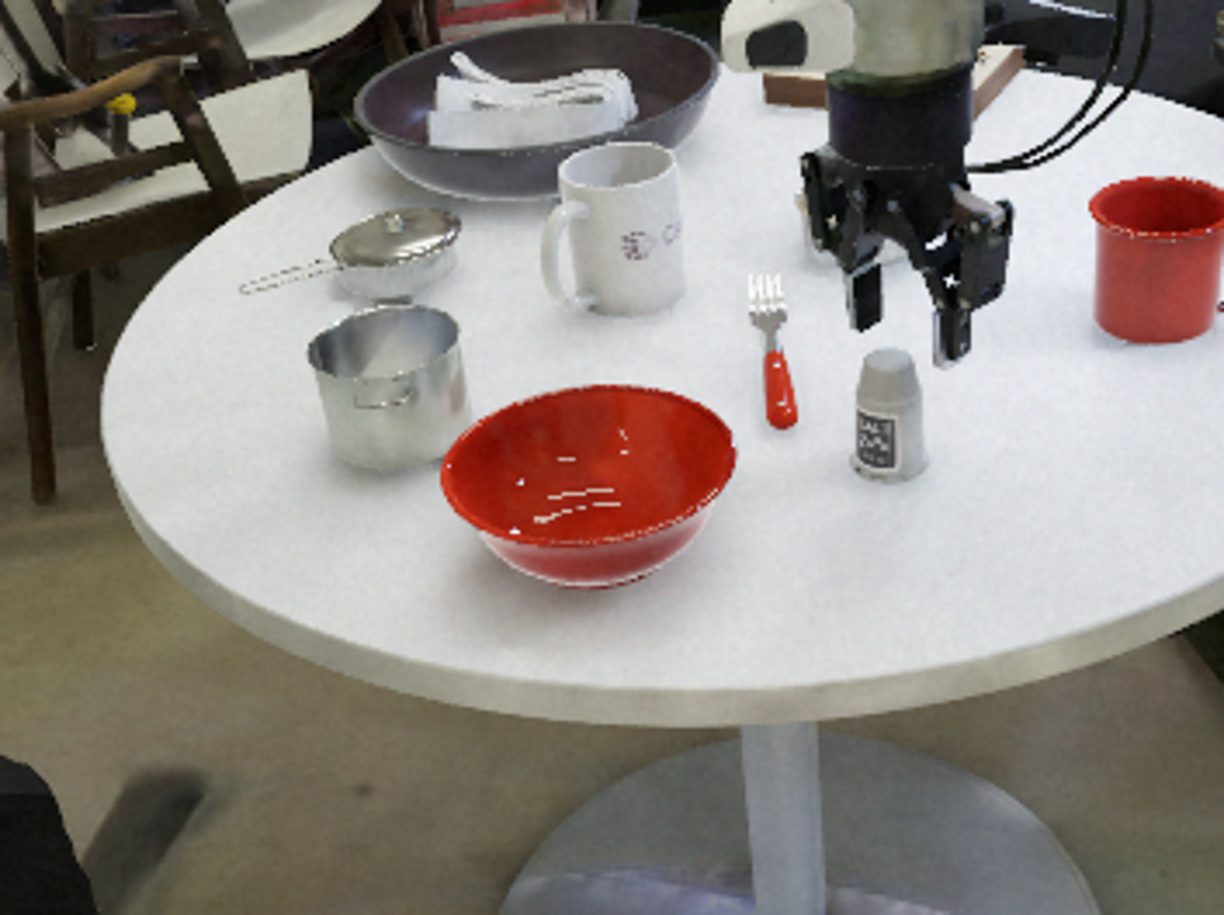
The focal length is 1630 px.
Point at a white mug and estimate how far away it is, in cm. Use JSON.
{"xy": [646, 258], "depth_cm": 111.7}
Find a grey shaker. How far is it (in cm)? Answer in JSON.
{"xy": [892, 372], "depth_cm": 90.8}
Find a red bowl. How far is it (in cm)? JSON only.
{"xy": [518, 483], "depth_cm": 94.0}
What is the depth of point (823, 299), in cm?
113.9
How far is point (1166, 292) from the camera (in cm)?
101.9
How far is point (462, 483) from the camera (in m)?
0.90
